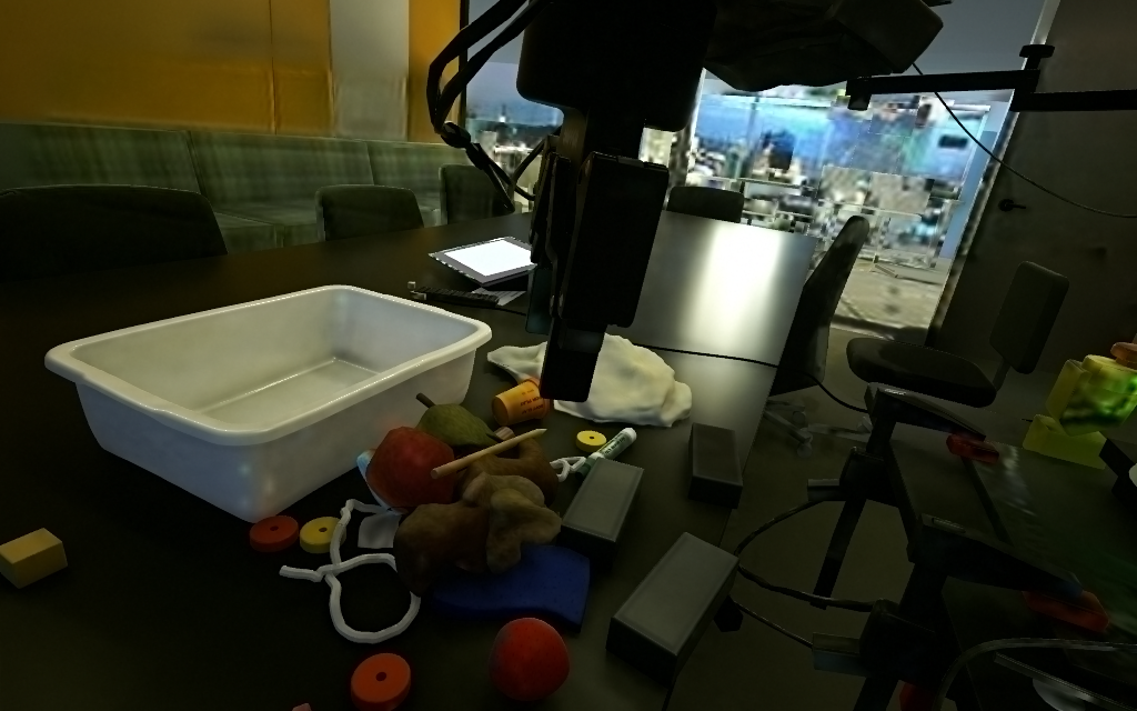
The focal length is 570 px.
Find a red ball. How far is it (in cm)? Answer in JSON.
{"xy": [519, 673], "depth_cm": 34.0}
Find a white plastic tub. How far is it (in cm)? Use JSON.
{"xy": [225, 429], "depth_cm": 42.0}
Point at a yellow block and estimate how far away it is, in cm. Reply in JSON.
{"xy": [28, 552], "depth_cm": 39.7}
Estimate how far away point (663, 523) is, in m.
0.550
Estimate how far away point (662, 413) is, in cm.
74.1
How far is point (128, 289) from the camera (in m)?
1.003
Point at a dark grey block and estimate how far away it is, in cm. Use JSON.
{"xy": [596, 511], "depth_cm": 50.5}
